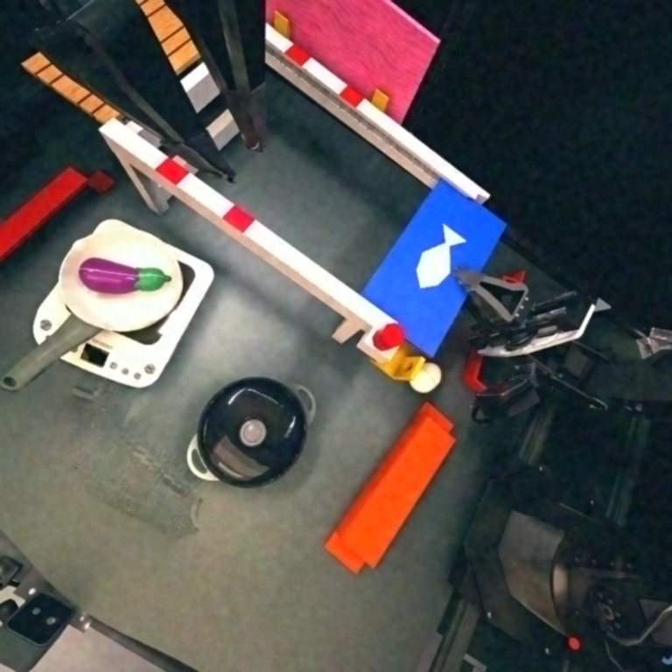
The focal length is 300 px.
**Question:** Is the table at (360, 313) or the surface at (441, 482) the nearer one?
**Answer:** the table at (360, 313)

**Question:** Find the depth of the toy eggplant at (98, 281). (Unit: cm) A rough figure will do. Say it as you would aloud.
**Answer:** thirty-two centimetres

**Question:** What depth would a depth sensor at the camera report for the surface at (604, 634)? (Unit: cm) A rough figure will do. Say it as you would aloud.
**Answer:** thirty-one centimetres

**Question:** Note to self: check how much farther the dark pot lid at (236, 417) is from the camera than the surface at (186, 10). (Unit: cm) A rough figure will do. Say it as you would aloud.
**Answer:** nineteen centimetres

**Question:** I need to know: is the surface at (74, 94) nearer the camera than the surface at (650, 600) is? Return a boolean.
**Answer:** false

